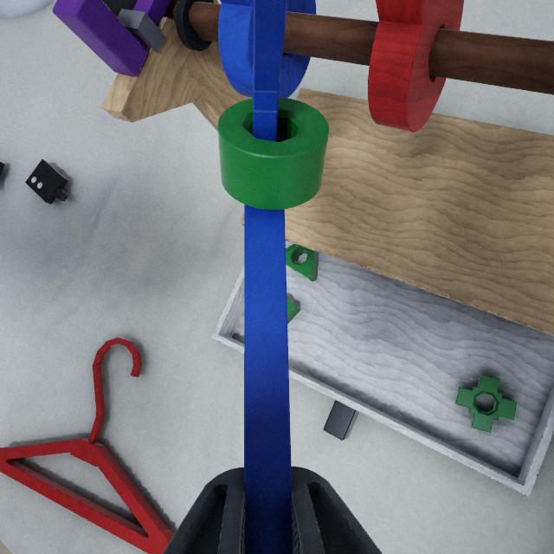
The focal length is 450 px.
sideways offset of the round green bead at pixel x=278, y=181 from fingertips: Right: 0.002 metres
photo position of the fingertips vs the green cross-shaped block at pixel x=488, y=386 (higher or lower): Lower
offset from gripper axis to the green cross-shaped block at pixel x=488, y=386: Right: 0.127 metres, down: 0.032 metres
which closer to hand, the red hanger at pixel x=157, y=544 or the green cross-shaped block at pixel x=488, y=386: The green cross-shaped block
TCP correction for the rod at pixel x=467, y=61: Right: 0.066 metres, up: 0.109 metres
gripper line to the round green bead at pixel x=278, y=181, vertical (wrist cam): Up: 0.065 metres
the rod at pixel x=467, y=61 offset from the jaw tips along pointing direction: 0.060 metres
